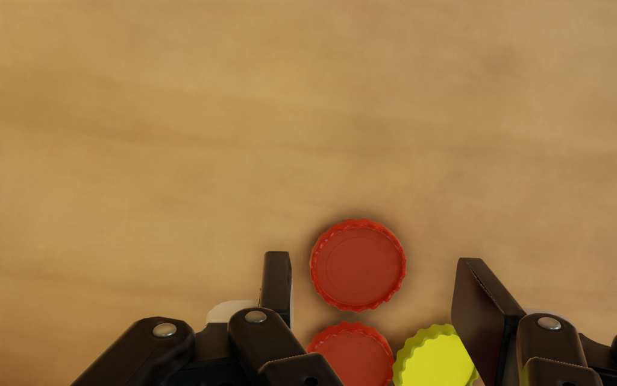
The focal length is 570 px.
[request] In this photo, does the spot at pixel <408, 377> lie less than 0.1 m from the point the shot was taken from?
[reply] No
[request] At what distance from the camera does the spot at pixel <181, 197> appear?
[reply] 0.181 m
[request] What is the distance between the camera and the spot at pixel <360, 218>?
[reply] 0.187 m
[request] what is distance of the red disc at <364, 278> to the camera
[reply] 0.189 m
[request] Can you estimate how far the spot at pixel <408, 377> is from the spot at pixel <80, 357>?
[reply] 0.112 m
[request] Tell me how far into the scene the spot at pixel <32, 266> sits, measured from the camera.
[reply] 0.185 m
